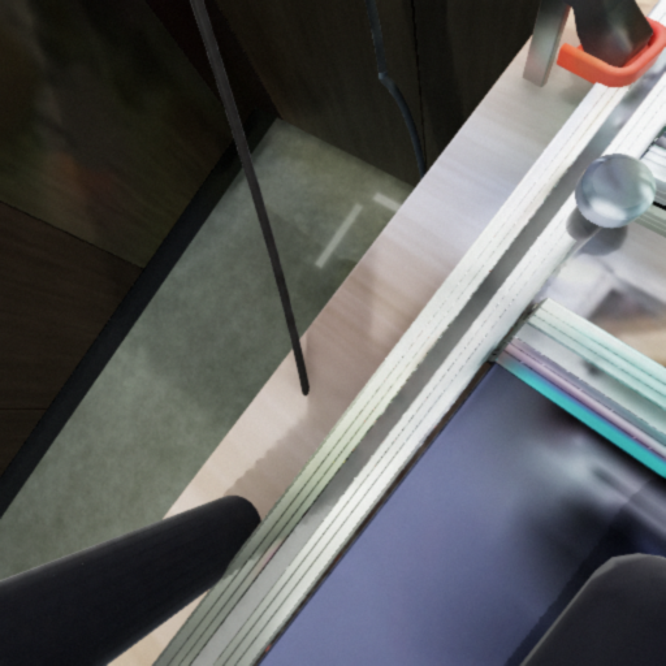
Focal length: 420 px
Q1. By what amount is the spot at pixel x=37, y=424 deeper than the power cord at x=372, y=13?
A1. approx. 0.754m

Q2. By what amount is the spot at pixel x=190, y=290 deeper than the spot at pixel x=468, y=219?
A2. approx. 0.941m

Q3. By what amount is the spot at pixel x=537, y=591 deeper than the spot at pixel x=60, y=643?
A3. approx. 0.055m

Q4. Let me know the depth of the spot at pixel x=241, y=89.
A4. approx. 1.041m

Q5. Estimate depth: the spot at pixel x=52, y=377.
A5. approx. 1.066m

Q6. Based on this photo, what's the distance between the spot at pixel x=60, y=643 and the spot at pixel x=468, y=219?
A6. approx. 0.250m

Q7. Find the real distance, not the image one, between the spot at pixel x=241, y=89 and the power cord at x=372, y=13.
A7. approx. 0.782m

